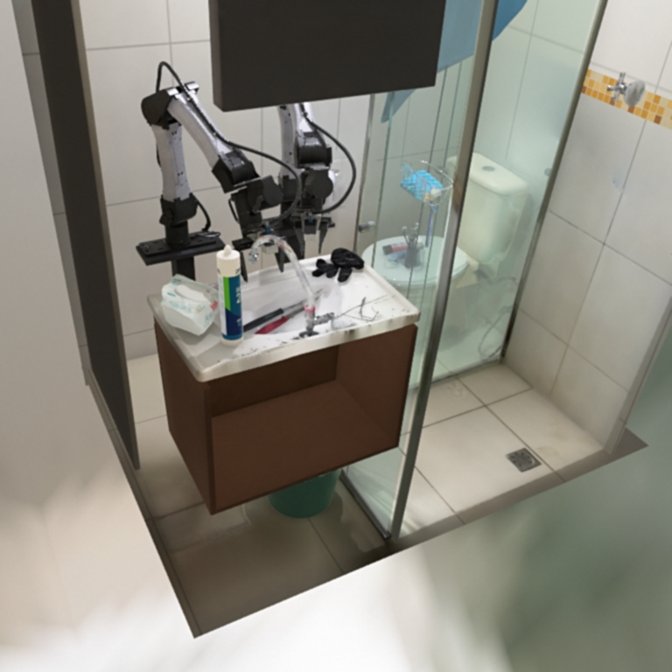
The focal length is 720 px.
the spot at <203, 306> depth value: 1.63 m.
greater camera distance (the chrome tap spout @ <311, 301>, the spot at <221, 390>): The spot at <221, 390>.
nearer of the black glove @ <351, 258> and the spot at <255, 180>: The spot at <255, 180>.
farther object (the spot at <290, 515> | the spot at <327, 177>): The spot at <290, 515>.
distance camera to the spot at <174, 181>: 1.81 m.
the spot at <266, 240> z-depth: 1.55 m.
the chrome tap spout @ <311, 301> ↔ the spot at <327, 177> distance: 0.32 m.
